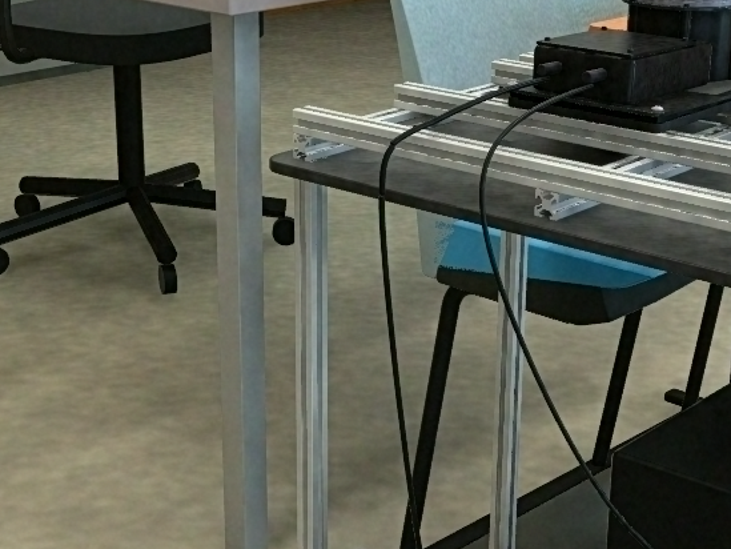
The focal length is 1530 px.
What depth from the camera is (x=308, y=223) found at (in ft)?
3.992

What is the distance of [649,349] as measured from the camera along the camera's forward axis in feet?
8.292

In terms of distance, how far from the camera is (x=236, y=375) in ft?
5.872

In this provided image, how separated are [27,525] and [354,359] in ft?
2.297

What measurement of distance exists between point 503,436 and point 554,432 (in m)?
0.728

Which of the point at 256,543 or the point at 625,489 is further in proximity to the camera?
the point at 256,543

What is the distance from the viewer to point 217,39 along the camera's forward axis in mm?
1673

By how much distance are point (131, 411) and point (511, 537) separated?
88.4cm

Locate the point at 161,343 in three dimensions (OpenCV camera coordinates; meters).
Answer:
(-0.338, 0.114, 2.541)

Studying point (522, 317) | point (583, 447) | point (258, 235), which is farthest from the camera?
point (583, 447)

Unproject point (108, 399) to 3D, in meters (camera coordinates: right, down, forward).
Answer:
(-0.390, 0.189, 2.323)

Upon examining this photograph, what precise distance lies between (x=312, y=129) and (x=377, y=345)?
1368 millimetres

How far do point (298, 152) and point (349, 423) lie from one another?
1.089 m

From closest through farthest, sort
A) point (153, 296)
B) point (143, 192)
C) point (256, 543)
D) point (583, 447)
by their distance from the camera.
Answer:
1. point (256, 543)
2. point (583, 447)
3. point (153, 296)
4. point (143, 192)

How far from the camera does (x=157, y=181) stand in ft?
10.086

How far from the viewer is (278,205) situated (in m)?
3.003

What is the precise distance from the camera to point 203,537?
1.920m

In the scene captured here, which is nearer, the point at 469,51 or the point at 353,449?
the point at 469,51

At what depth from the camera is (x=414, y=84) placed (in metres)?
1.286

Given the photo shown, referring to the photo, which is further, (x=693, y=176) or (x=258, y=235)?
(x=258, y=235)

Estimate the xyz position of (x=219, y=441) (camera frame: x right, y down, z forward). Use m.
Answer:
(-0.209, 0.238, 2.184)

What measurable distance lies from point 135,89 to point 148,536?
1215mm

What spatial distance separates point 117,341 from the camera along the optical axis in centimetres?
254.5
